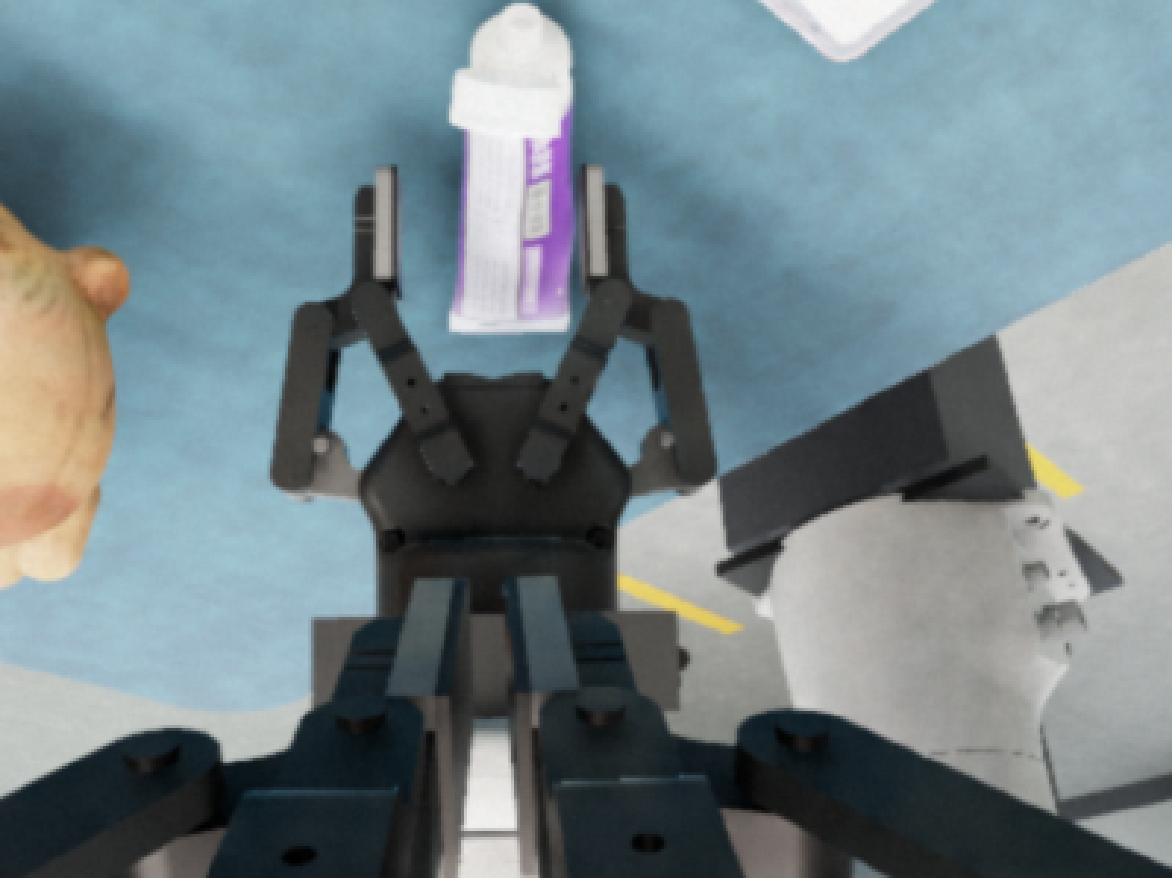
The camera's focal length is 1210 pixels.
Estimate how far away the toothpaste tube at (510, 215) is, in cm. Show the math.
True size ≈ 4.0 cm
Opposite edges: (461, 212), (575, 219)
Size in pixels = √((575 - 461)² + (219 - 212)²) = 114 px
Distance from the camera = focal length · true size / size in pixels = 1210 · 4.0 / 114 = 42.5 cm
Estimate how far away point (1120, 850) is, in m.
0.094
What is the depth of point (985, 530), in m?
0.650
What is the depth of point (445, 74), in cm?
39.5
